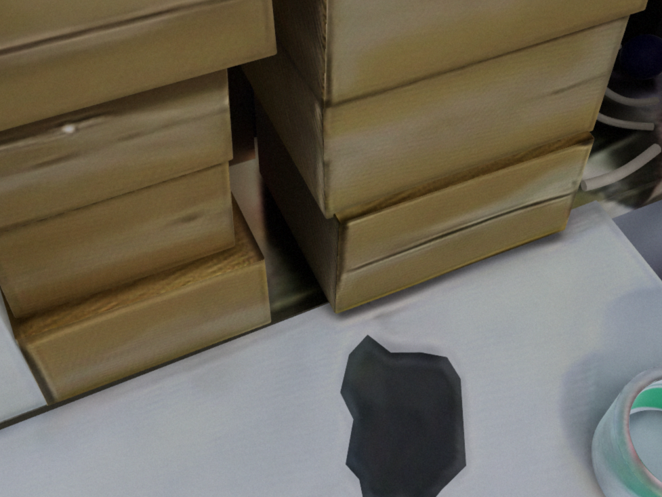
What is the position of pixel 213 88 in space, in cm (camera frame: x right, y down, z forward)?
(-5.5, -7.5, 42.6)

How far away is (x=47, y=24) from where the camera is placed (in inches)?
13.47

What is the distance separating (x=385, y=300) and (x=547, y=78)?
0.629 ft

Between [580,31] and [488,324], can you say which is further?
[488,324]

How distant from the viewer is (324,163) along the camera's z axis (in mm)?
485

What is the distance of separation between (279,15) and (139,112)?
88mm

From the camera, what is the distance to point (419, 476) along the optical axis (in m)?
0.550

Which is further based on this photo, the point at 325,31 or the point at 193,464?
the point at 193,464

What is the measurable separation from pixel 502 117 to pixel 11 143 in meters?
0.271

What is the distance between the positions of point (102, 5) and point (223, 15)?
2.02 inches

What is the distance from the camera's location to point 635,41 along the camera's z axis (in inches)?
29.32

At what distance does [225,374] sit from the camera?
0.582 metres

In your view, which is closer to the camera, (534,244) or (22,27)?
(22,27)

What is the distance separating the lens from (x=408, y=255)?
0.588 meters

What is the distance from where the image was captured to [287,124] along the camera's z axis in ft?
1.737

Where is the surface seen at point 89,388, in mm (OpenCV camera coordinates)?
(-150, 87, 569)

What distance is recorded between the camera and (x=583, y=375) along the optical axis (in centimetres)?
59.5

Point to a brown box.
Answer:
(168,321)
